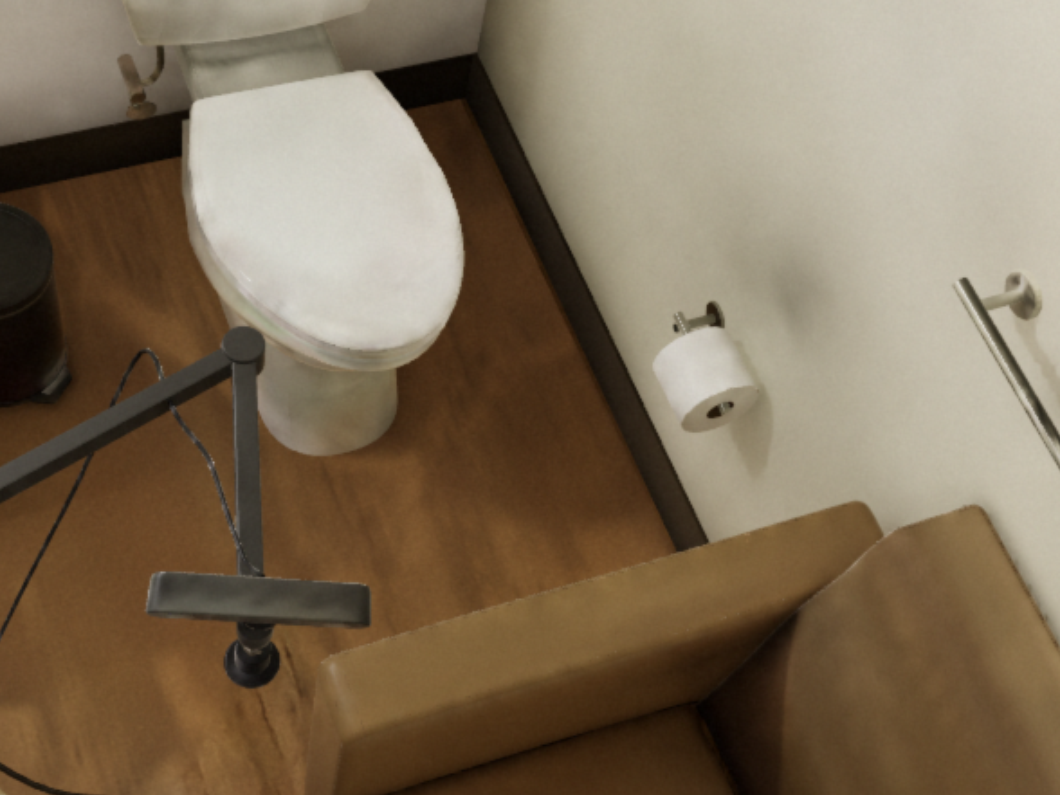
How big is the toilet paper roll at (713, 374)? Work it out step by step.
Physical size ≈ 11.7 cm
Opposite edges: (667, 398), (742, 360)
Size in pixels = √((742 − 667)² + (398 − 360)²) = 84 px
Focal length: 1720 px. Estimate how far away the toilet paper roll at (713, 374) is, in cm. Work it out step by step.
Depth = focal length × physical size / size in pixels = 1720 × 11.7 / 84 = 239.6 cm
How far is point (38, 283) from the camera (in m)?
2.582
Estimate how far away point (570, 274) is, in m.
2.989
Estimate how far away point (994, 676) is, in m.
1.848
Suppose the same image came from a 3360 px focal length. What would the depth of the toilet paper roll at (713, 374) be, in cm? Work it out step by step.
Depth = focal length × physical size / size in pixels = 3360 × 11.7 / 84 = 468.0 cm
